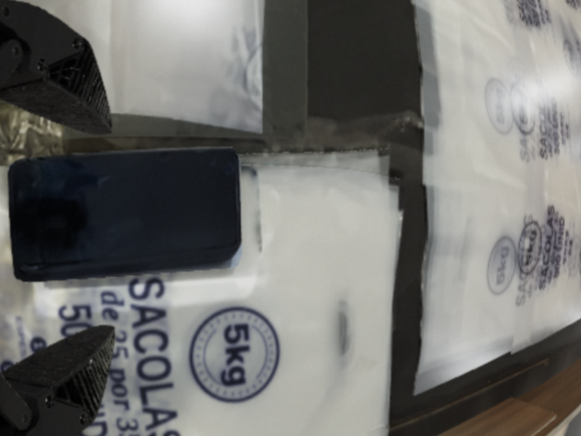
From the viewpoint of this photo, the phone at (187, 219) is 238 mm away.
From the viewpoint of this photo, the spot at pixel (29, 236) is 192 mm away.
From the viewpoint of this photo, the spot at pixel (87, 395) is 123 mm away.
From the viewpoint of this photo, the spot at pixel (347, 200) is 302 mm away.
From the viewpoint of this photo, the spot at pixel (293, 372) is 280 mm away.
From the viewpoint of this photo, the spot at pixel (179, 263) is 236 mm away.
Between the spot at pixel (191, 92) and the spot at pixel (365, 362), the more distant from the lens is the spot at pixel (365, 362).
